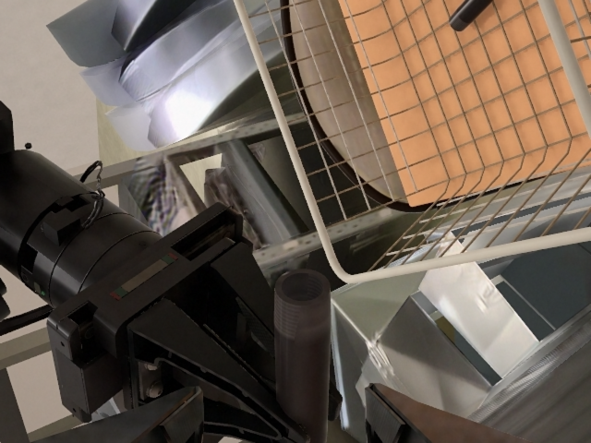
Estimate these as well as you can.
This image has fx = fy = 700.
foreground pick, the grey-white metal duct located at (492, 329) vs the surface at (500, 137) ... surface at (500, 137)
distance from camera to the white wire basket located at (558, 29) (mm) ... 456
nearest to cam (the surface at (384, 311)|the surface at (286, 76)) ... surface at (384, 311)
